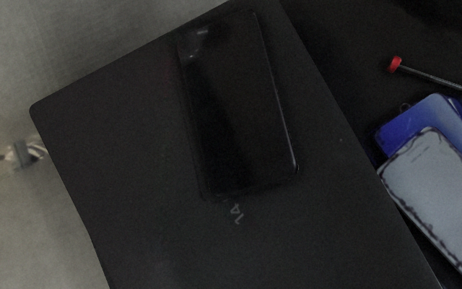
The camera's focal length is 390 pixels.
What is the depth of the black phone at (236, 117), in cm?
34.2
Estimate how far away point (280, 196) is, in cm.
32.5
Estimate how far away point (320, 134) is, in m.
0.328
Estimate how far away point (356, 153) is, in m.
0.323
